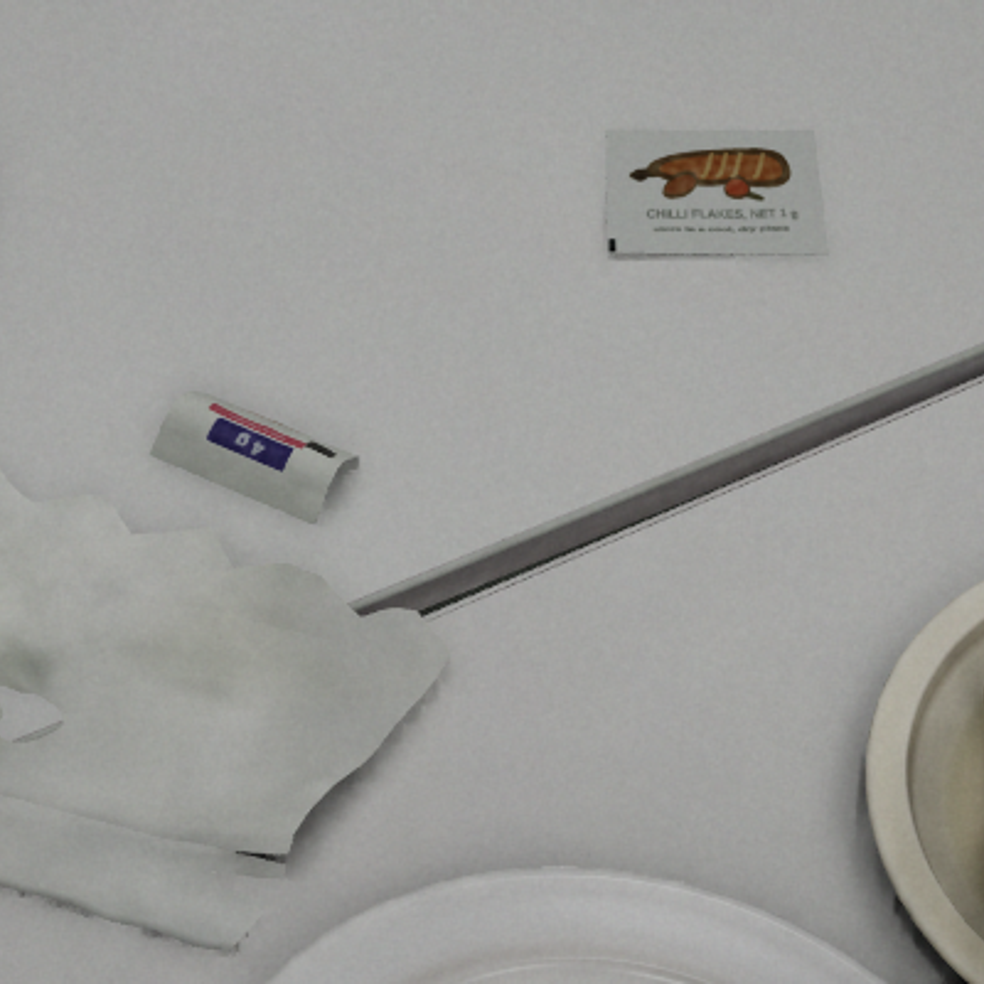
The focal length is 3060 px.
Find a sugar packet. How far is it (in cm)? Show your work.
Position in the image: (242, 451)
Opposite edges: (165, 418), (329, 487)
Apparent size = sqrt((329 - 165)**2 + (487 - 418)**2) = 178 px
True size ~ 4.9 cm
Distance = focal length * true size / apparent size = 3060 * 4.9 / 178 = 84.2 cm
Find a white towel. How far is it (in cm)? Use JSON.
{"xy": [257, 719], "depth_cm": 76.3}
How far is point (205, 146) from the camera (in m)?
0.88
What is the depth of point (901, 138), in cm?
87.8
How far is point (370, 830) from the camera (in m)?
0.75
